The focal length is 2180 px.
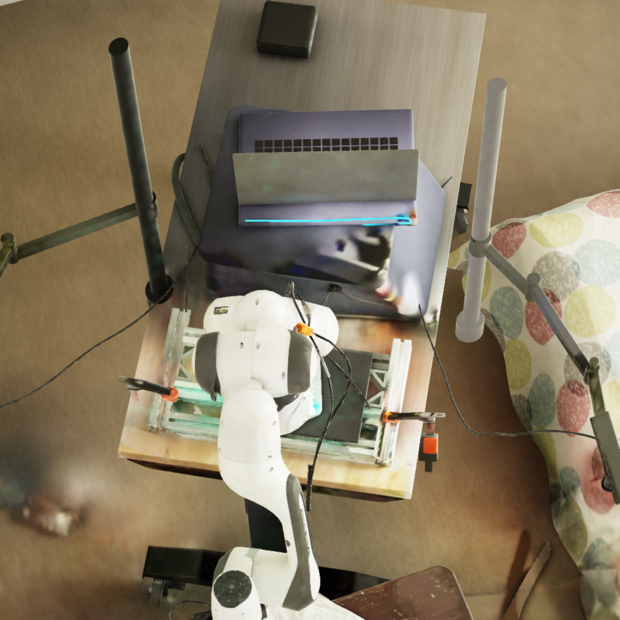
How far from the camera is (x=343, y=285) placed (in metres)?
4.402

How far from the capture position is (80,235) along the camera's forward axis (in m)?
4.321

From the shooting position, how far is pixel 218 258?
442.8 cm

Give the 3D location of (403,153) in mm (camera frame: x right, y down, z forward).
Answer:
(182, -304, 4240)

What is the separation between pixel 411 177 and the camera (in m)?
4.349

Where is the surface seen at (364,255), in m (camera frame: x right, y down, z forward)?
(0.111, -0.111, 4.421)

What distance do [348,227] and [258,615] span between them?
94.8cm

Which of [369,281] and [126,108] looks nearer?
[126,108]

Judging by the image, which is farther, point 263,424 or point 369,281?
point 369,281

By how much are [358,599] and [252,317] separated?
749 mm

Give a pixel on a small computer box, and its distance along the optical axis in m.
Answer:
[285,28], 4.908 m

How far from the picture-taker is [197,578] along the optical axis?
5060 mm

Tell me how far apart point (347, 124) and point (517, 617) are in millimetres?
1310

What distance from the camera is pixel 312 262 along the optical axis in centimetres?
441.7

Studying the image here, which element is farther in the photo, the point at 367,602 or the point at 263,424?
the point at 367,602

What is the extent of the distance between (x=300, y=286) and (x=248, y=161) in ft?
1.095

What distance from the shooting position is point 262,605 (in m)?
4.004

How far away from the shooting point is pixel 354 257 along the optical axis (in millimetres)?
4419

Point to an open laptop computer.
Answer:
(375, 147)
